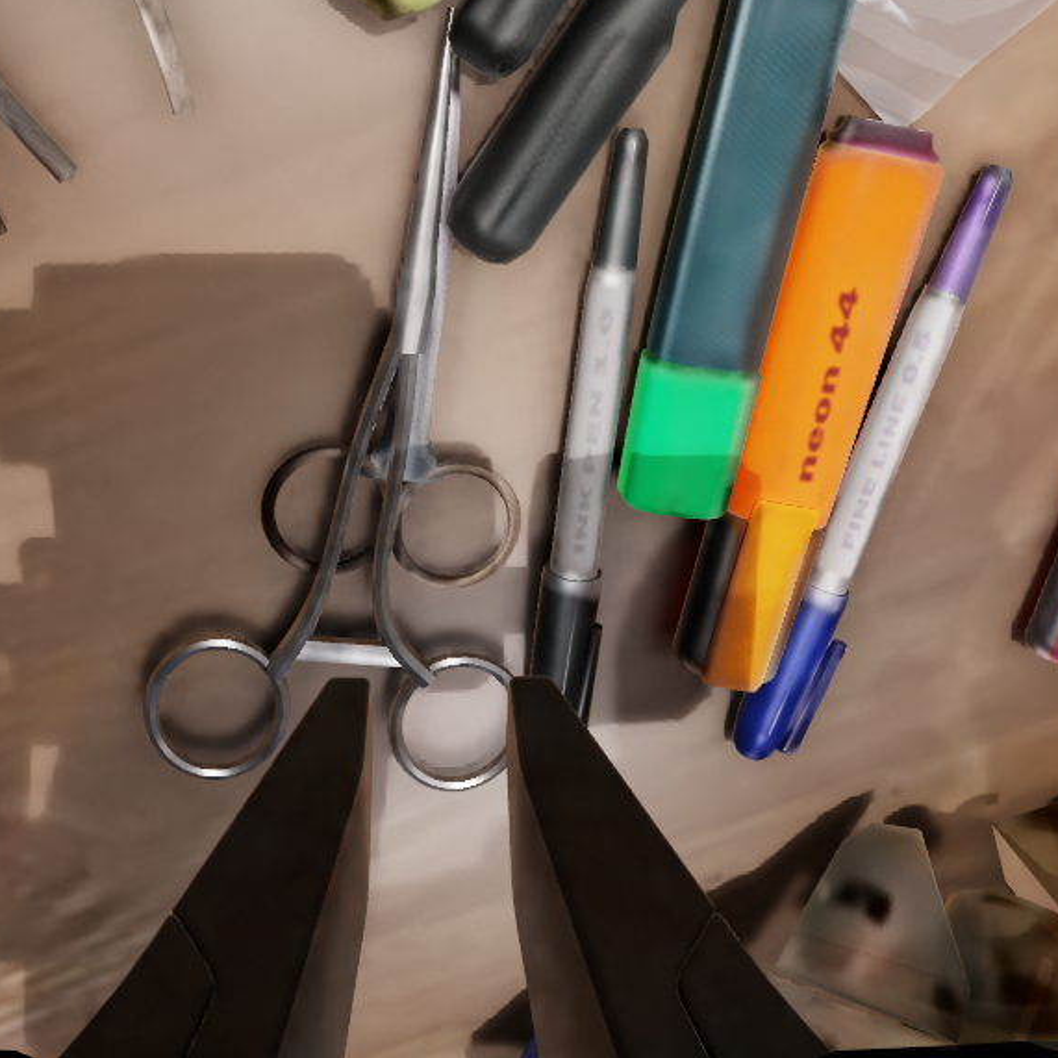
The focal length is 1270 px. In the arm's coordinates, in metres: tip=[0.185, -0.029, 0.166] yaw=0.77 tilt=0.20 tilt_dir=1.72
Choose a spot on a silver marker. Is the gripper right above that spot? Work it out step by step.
Silver marker: at (584, 478)
Spot straight below the gripper: (352, 317)
Error right in the image: about 0.046 m
Error up in the image: about -0.033 m
Image right, in the arm's axes = (cos(yaw), sin(yaw)) = (cos(0.77), sin(0.77)) = (0.718, 0.696)
Image up, in the arm's axes = (-sin(yaw), cos(yaw)) = (-0.696, 0.718)
Move = error right * image right + error up * image up = 0.046 * (0.718, 0.696) + (-0.033) * (-0.696, 0.718) = (0.056, 0.008) m
Target = tip + move = (0.185, -0.029) + (0.056, 0.008) = (0.241, -0.021) m
Distance to move = sqrt(0.056^2 + 0.008^2) = 0.057 m
Lined up (within 0.02 m)? 0.057 >= 0.02, so no
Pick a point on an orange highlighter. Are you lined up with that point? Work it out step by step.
Orange highlighter: at (838, 360)
Spot straight below the gripper: (352, 317)
Error right in the image: about 0.096 m
Error up in the image: about -0.008 m
Image right, in the arm's axes = (cos(yaw), sin(yaw)) = (cos(0.77), sin(0.77)) = (0.718, 0.696)
Image up, in the arm's axes = (-sin(yaw), cos(yaw)) = (-0.696, 0.718)
Move = error right * image right + error up * image up = 0.096 * (0.718, 0.696) + (-0.008) * (-0.696, 0.718) = (0.074, 0.061) m
Target = tip + move = (0.185, -0.029) + (0.074, 0.061) = (0.259, 0.032) m
Distance to move = sqrt(0.074^2 + 0.061^2) = 0.096 m
Lined up (within 0.02 m)? 0.096 >= 0.02, so no
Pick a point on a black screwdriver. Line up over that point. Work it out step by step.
Black screwdriver: at (634, 15)
Spot straight below the gripper: (352, 317)
Error right in the image: about 0.049 m
Error up in the image: about 0.059 m
Image right, in the arm's axes = (cos(yaw), sin(yaw)) = (cos(0.77), sin(0.77)) = (0.718, 0.696)
Image up, in the arm's axes = (-sin(yaw), cos(yaw)) = (-0.696, 0.718)
Move = error right * image right + error up * image up = 0.049 * (0.718, 0.696) + 0.059 * (-0.696, 0.718) = (-0.006, 0.076) m
Target = tip + move = (0.185, -0.029) + (-0.006, 0.076) = (0.179, 0.047) m
Distance to move = sqrt((-0.006)^2 + 0.076^2) = 0.076 m
Lined up to begin with (within 0.02 m)? 0.076 >= 0.02, so no
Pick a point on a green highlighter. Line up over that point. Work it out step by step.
Green highlighter: at (762, 58)
Spot straight below the gripper: (352, 317)
Error right in the image: about 0.075 m
Error up in the image: about 0.051 m
Image right, in the arm's axes = (cos(yaw), sin(yaw)) = (cos(0.77), sin(0.77)) = (0.718, 0.696)
Image up, in the arm's axes = (-sin(yaw), cos(yaw)) = (-0.696, 0.718)
Move = error right * image right + error up * image up = 0.075 * (0.718, 0.696) + 0.051 * (-0.696, 0.718) = (0.018, 0.089) m
Target = tip + move = (0.185, -0.029) + (0.018, 0.089) = (0.203, 0.060) m
Distance to move = sqrt(0.018^2 + 0.089^2) = 0.091 m
Lined up to begin with (within 0.02 m)? 0.091 >= 0.02, so no
